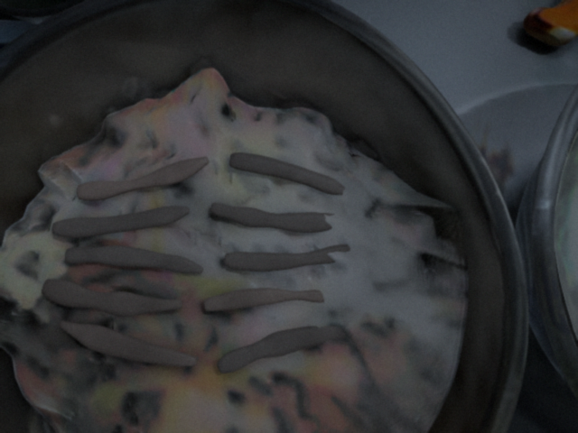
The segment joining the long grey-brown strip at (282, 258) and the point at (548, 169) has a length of 16 centimeters.
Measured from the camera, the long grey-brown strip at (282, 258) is 31 centimeters away.
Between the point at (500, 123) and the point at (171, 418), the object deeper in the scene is the point at (500, 123).
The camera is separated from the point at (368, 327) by 30 centimeters.
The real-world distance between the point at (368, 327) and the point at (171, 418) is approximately 14 centimeters.
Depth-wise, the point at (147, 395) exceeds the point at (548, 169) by 6 centimeters.
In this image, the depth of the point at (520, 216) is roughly 32 centimeters.
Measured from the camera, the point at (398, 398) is 27 centimeters away.
